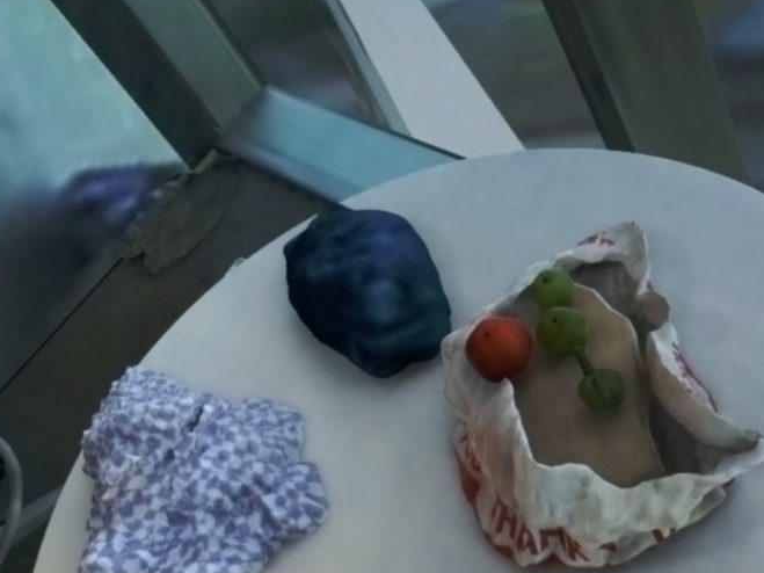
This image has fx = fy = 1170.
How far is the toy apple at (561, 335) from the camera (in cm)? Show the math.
Physical size ≈ 5.0 cm
Edge pixels: (561, 307), (561, 359)
Apparent size = 359 - 307 = 52 px
Depth = focal length × physical size / apparent size = 1170 × 5.0 / 52 = 112.5 cm
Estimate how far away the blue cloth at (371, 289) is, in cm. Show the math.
Physical size ≈ 16.7 cm
Edge pixels: (316, 338), (424, 243)
Apparent size = √((424 - 316)² + (338 - 243)²) = 144 px
Depth = focal length × physical size / apparent size = 1170 × 16.7 / 144 = 135.7 cm
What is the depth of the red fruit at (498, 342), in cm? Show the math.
Physical size ≈ 6.5 cm
Edge pixels: (498, 316), (498, 383)
Apparent size = 383 - 316 = 67 px
Depth = focal length × physical size / apparent size = 1170 × 6.5 / 67 = 113.5 cm
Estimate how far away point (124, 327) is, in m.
2.822
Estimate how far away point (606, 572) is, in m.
1.068
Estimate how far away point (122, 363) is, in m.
2.749
